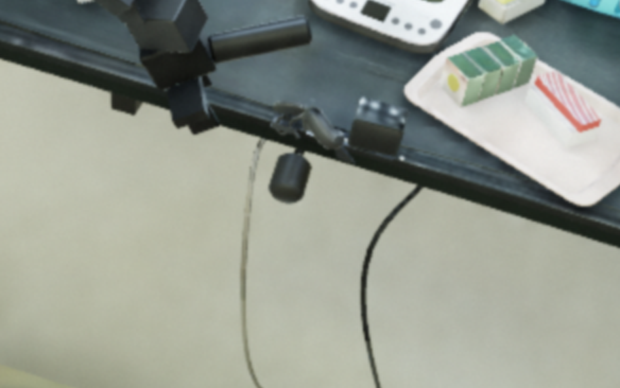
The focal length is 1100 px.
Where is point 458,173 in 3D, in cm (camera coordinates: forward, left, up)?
(100.7, -13.7, 1.9)

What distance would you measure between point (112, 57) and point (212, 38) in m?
0.221

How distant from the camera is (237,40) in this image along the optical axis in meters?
0.873

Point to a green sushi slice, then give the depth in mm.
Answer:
(496, 69), 1053 mm

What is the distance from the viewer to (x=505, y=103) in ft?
3.535

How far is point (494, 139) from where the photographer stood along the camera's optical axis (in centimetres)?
103.9

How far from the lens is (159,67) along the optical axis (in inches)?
34.10

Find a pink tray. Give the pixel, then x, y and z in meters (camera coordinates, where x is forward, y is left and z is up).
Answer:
[619, 159], at (1.032, -0.294, 0.032)

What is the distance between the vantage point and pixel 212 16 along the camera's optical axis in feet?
3.691

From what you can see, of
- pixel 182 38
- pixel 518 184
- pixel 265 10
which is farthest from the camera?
pixel 265 10

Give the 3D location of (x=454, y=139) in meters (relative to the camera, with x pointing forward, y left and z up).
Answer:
(1.037, -0.137, 0.052)

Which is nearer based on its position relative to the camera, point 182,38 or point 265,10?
point 182,38

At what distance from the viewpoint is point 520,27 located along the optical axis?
117.1 centimetres

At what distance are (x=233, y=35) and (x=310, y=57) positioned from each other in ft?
0.756

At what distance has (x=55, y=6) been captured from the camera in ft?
3.633

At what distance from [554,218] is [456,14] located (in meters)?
0.250

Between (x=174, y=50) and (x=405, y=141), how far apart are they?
27.0cm

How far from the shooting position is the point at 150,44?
2.801ft

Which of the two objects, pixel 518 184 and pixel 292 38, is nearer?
pixel 292 38
